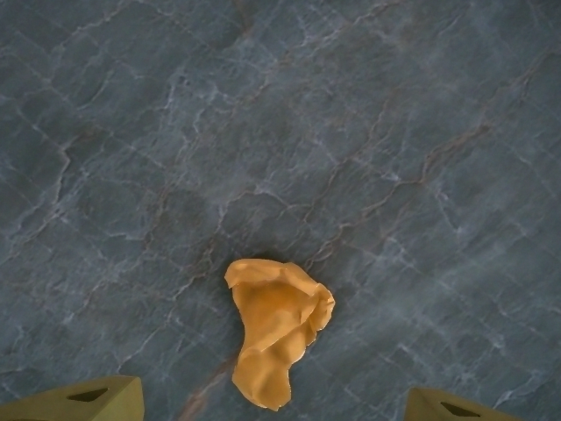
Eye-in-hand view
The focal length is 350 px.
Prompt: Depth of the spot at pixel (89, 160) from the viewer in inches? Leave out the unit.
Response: 5

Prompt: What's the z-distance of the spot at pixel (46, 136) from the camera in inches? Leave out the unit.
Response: 5

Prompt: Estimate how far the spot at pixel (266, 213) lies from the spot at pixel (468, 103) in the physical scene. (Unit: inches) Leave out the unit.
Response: 3

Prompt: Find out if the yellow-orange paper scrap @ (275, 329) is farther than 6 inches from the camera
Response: nope

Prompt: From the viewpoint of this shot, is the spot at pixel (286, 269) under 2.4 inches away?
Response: nope

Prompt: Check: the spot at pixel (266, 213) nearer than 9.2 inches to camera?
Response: yep

